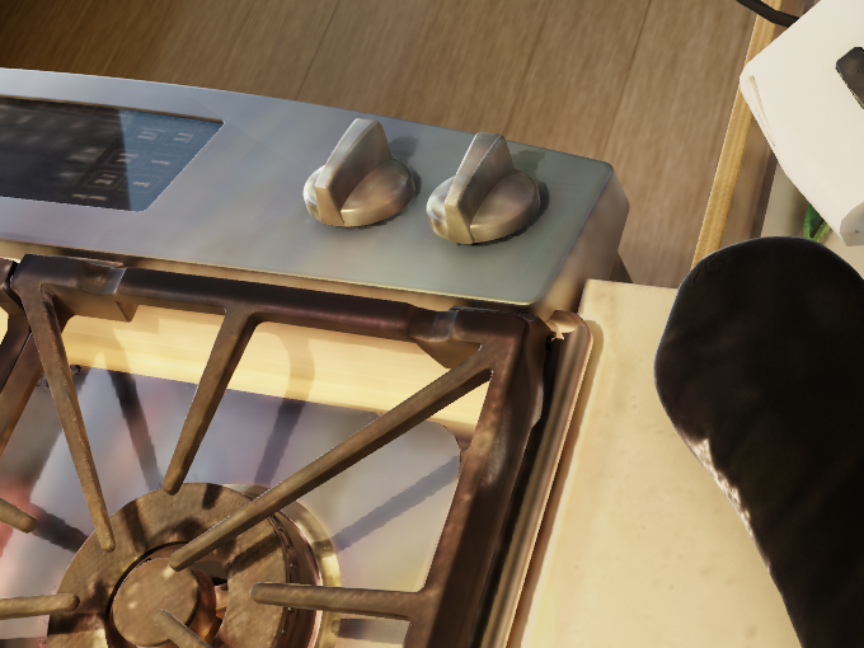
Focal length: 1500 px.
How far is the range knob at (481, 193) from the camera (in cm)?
69.8
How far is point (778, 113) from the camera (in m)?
0.43
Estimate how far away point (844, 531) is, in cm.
56.3
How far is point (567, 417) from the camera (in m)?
0.65
